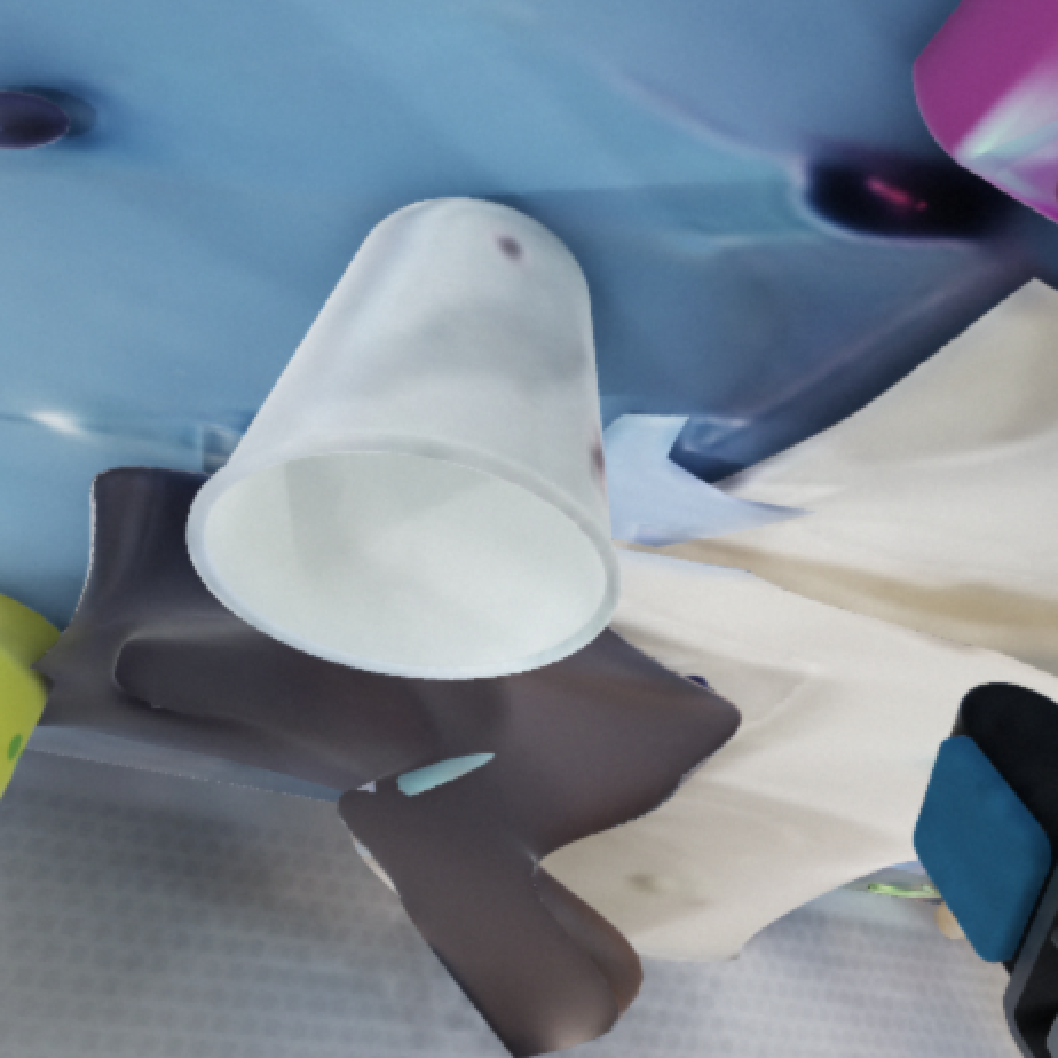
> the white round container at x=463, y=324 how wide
0.065 metres.
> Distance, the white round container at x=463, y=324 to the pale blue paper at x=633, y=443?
0.093 metres.
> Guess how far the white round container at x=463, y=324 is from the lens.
0.140 metres.
